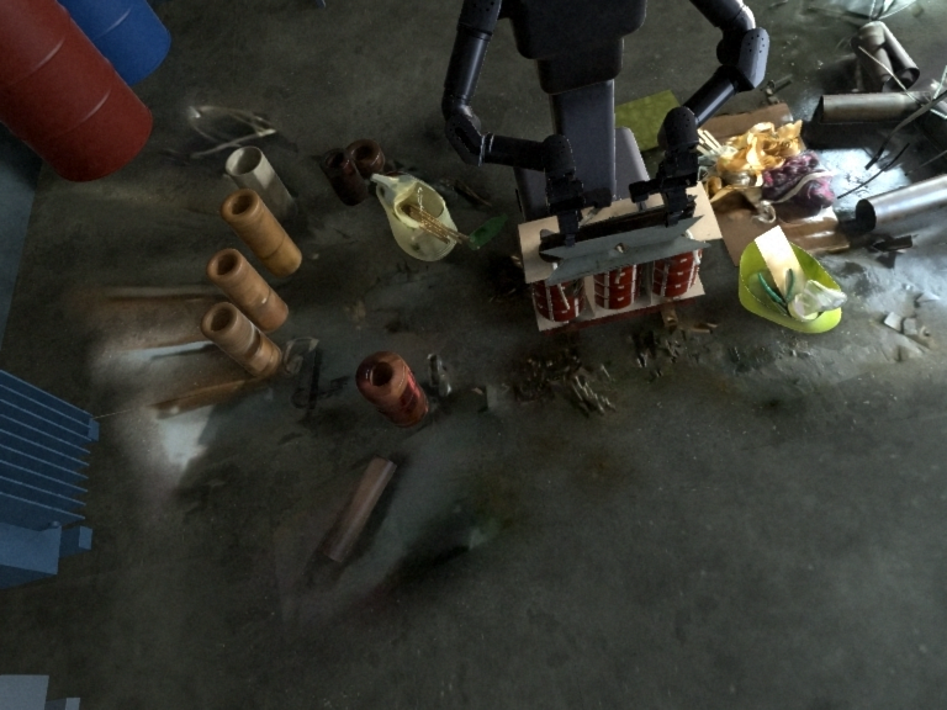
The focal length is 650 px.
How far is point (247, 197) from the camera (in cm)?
251.3
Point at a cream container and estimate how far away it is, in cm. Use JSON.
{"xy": [408, 208], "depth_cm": 275.2}
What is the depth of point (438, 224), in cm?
244.6
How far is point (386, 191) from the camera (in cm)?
250.7
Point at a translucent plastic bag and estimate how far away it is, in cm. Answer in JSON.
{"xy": [807, 300], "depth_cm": 214.7}
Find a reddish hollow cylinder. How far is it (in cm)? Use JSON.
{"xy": [397, 393], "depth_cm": 212.4}
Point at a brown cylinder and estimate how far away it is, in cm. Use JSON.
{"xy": [276, 254], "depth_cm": 267.0}
